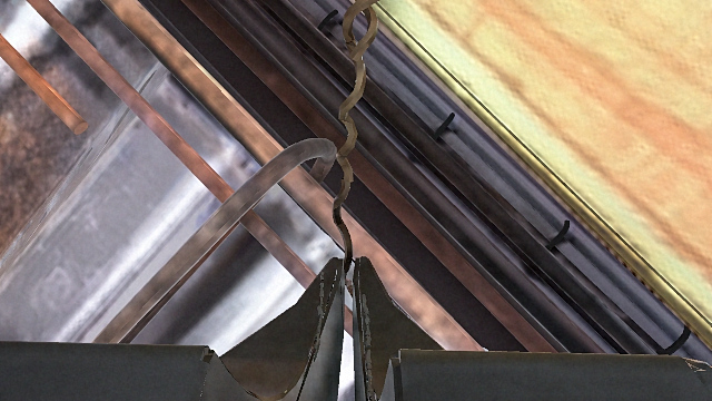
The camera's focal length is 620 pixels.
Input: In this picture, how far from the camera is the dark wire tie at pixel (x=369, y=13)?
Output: approximately 11.4 centimetres
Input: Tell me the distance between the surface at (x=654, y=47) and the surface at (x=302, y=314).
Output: approximately 7.6 centimetres
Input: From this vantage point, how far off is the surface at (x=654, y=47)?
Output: approximately 10.9 centimetres
